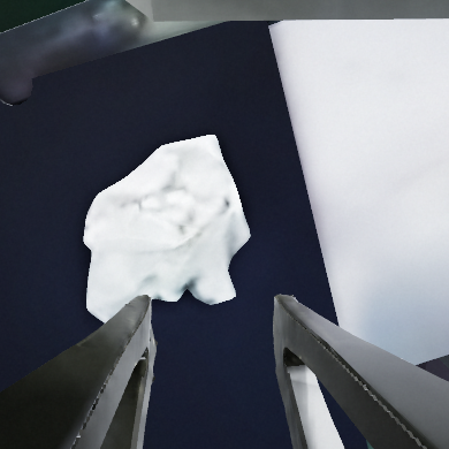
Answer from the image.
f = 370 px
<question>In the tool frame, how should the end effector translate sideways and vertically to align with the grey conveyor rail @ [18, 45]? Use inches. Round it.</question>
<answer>5 inches to the left, 3 inches up</answer>
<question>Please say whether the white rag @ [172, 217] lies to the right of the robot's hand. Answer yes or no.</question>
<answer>No</answer>
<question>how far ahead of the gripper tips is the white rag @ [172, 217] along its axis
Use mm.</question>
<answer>Roughly 170 millimeters</answer>
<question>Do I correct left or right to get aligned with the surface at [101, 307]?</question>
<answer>Left</answer>
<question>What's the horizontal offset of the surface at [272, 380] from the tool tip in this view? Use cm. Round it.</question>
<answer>6 centimeters to the right</answer>
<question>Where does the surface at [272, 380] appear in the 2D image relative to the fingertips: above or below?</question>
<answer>Below</answer>
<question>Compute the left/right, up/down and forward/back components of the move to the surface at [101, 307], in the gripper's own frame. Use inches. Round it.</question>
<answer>3 inches to the left, 5 inches down, 6 inches forward</answer>
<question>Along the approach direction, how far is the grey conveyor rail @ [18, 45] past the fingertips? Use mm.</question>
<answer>Roughly 203 millimeters</answer>
